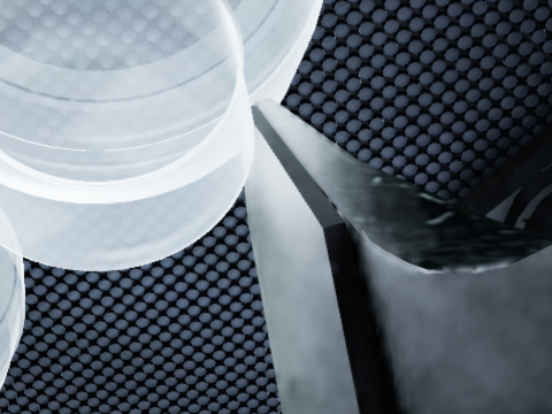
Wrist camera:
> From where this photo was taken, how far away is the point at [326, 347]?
The picture puts the point at [326, 347] at a depth of 10.0 cm.
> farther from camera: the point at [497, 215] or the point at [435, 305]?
Ranking the point at [497, 215] and the point at [435, 305] by depth, the farther comes out as the point at [497, 215].
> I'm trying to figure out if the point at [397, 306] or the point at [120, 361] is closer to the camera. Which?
When the point at [397, 306] and the point at [120, 361] are compared by distance to the camera, the closer is the point at [397, 306].
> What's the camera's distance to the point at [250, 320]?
The point at [250, 320] appears at a camera distance of 42.5 cm.
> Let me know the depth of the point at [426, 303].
The distance between the lens and the point at [426, 303] is 7.4 cm.
